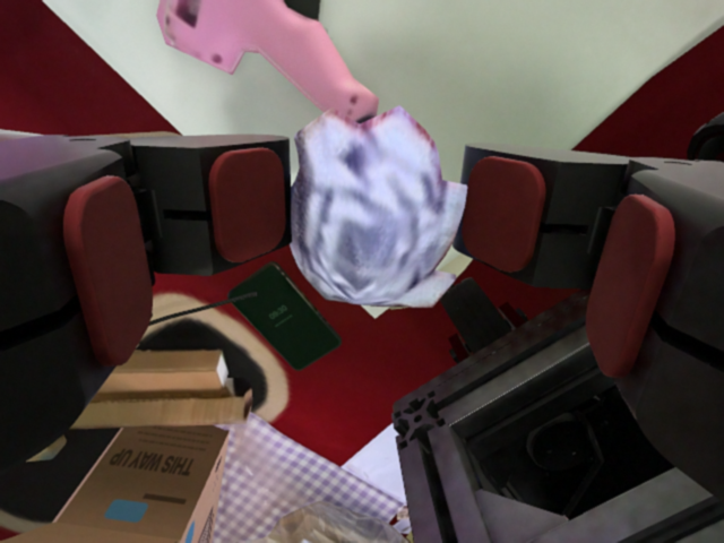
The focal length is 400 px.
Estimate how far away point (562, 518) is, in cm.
18.3
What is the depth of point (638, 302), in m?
0.070
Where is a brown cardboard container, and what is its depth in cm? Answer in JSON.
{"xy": [134, 415], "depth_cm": 52.2}
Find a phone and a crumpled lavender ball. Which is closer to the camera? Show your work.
Phone: pixel (279, 313), depth ≈ 52.0 cm
Crumpled lavender ball: pixel (371, 207), depth ≈ 13.2 cm
Comparison: 13.2 < 52.0
Closer to the camera: crumpled lavender ball
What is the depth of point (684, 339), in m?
0.066
